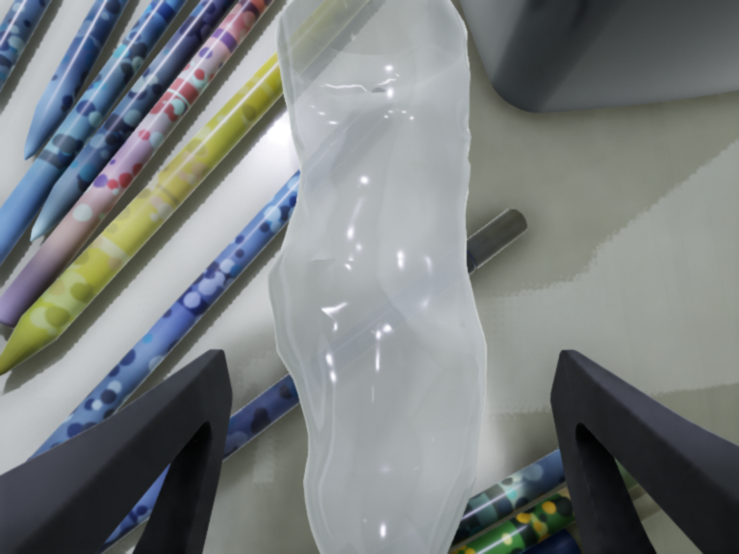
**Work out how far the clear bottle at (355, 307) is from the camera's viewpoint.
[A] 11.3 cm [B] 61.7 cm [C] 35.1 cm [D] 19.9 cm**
[A] 11.3 cm

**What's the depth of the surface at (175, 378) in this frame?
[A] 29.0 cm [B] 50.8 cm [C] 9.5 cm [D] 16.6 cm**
[C] 9.5 cm

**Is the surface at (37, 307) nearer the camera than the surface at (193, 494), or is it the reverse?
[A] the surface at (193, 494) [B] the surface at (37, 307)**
[A] the surface at (193, 494)

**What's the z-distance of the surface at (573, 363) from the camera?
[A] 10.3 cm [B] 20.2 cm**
[A] 10.3 cm

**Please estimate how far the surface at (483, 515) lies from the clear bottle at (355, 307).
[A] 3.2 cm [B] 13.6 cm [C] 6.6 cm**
[C] 6.6 cm

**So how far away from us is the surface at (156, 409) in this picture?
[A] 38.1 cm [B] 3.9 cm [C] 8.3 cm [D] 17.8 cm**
[C] 8.3 cm

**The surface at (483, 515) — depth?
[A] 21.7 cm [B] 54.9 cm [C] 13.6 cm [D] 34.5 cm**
[C] 13.6 cm

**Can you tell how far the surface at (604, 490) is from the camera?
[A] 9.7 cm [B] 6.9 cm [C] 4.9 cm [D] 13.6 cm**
[A] 9.7 cm

